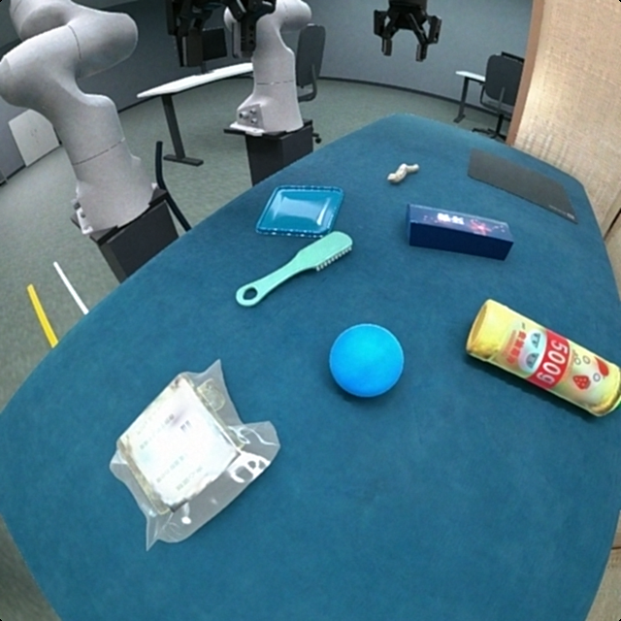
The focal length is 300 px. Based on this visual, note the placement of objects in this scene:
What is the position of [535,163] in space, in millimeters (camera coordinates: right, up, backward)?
(695, 455, -672)

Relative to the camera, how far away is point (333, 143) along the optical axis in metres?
0.658

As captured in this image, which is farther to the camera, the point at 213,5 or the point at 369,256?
the point at 369,256

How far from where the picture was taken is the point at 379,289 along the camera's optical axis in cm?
35.1

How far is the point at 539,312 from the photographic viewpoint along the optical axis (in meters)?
0.321

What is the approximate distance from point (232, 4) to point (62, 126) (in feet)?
1.140

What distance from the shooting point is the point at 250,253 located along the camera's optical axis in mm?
398

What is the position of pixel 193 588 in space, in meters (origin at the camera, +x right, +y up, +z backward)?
(-0.095, -0.226, -0.158)

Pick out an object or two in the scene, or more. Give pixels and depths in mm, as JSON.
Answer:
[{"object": "blue ball", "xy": [354, 352], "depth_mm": 232}, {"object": "mint green brush", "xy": [318, 249], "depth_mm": 375}, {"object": "dark blue long box", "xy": [421, 231], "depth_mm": 380}, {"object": "clear plastic food package", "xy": [180, 448], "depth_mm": 201}, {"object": "clear blue plastic tray", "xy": [310, 218], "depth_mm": 438}, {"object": "yellow bottle", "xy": [592, 386], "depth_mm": 201}]

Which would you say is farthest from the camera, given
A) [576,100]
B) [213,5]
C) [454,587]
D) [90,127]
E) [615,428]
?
[576,100]

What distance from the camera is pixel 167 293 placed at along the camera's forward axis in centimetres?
35.8

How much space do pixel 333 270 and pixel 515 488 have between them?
32.0 centimetres

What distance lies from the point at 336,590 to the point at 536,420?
248 mm

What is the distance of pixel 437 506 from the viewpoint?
20.0 centimetres

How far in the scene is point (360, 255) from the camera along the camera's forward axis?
15.34 inches

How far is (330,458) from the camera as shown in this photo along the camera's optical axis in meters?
0.234

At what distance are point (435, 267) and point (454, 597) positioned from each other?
373mm

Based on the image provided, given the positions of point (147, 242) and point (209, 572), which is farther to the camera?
point (147, 242)
